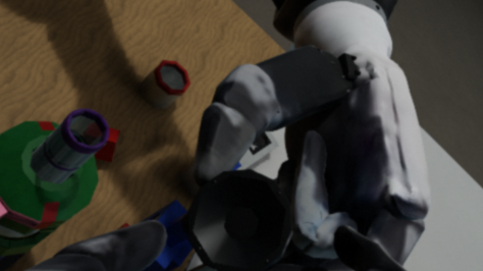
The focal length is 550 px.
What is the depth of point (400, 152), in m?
0.224
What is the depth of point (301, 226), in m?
0.217
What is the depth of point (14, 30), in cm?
49.0
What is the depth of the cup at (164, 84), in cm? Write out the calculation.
True size ≈ 5.0 cm
Endpoints: (147, 102), (182, 67)
Apparent size = √((182 - 147)² + (102 - 67)²) = 49 px
Depth = focal length × true size / apparent size = 550 × 5.0 / 49 = 56.1 cm
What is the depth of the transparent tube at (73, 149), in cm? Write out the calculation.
True size ≈ 2.3 cm
Endpoints: (54, 130), (85, 161)
Apparent size = √((85 - 54)² + (161 - 130)²) = 44 px
Depth = focal length × true size / apparent size = 550 × 2.3 / 44 = 28.8 cm
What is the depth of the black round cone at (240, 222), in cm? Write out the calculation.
True size ≈ 3.4 cm
Endpoints: (217, 269), (264, 175)
Apparent size = √((264 - 217)² + (269 - 175)²) = 105 px
Depth = focal length × true size / apparent size = 550 × 3.4 / 105 = 17.8 cm
